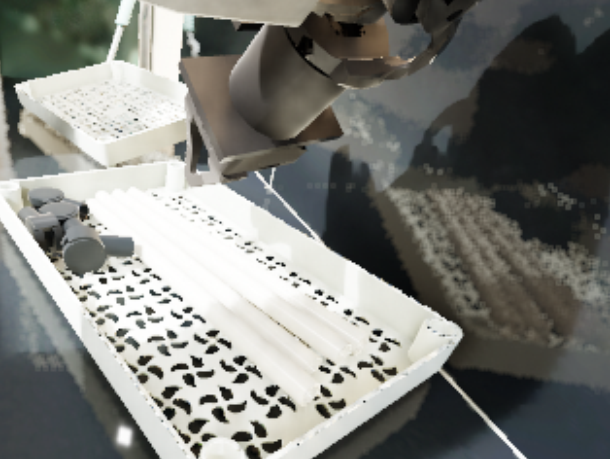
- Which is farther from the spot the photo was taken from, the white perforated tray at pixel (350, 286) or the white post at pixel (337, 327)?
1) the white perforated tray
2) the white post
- 1) the white perforated tray
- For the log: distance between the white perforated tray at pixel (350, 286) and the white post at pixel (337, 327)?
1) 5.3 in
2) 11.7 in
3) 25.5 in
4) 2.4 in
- 4) 2.4 in
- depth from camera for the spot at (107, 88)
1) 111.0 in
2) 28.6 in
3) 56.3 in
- 2) 28.6 in
